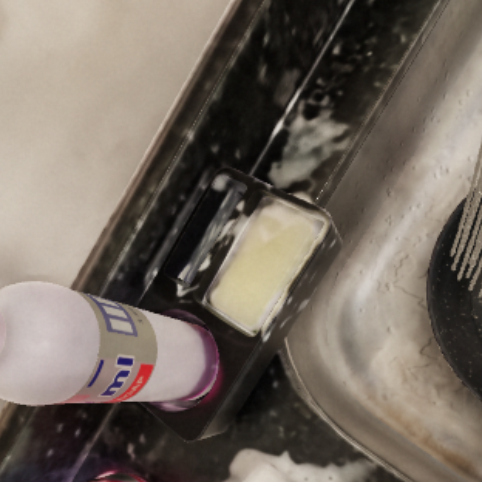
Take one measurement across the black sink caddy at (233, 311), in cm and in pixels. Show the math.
True size ≈ 11.7 cm
Opposite edges: (160, 268), (282, 341)
Size in the image = sqrt((282 - 160)^2 + (341 - 268)^2) = 142 px
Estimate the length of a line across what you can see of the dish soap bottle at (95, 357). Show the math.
True size ≈ 6.0 cm
Opposite edges: (87, 403), (107, 299)
Size in the image = sqrt((107 - 87)^2 + (403 - 299)^2) = 106 px
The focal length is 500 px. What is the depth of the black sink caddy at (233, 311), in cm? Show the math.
Distance = focal length * true size / size in the image = 500 * 11.7 / 142 = 41.2 cm
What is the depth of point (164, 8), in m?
0.330
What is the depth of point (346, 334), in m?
0.543
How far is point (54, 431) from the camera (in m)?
0.435
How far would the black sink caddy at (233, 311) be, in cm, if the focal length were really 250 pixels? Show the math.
Distance = focal length * true size / size in the image = 250 * 11.7 / 142 = 20.6 cm
